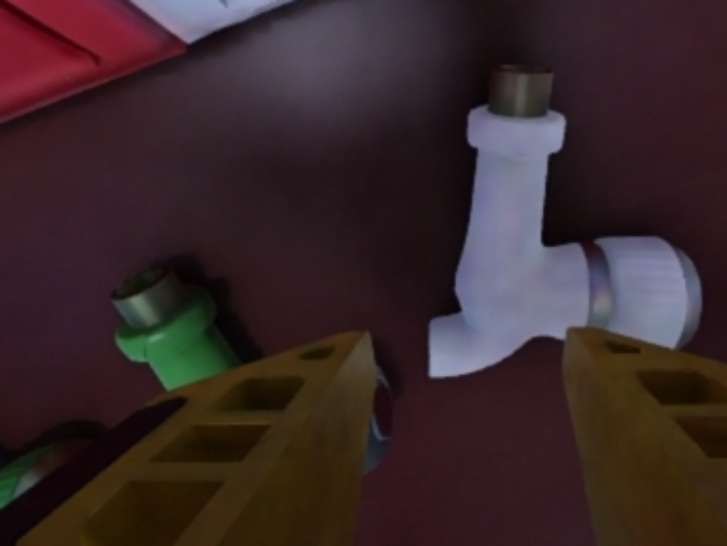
Euclidean distance the white faucet near 583,277 to the green faucet near 176,316 (mm)	127
Euclidean distance the spot at 38,157 to the spot at 383,258 (mm)	110
Euclidean distance the spot at 132,203 to the spot at 339,145 (mm)	71
Euclidean distance the spot at 540,448 to the spot at 481,444 (mm)	29
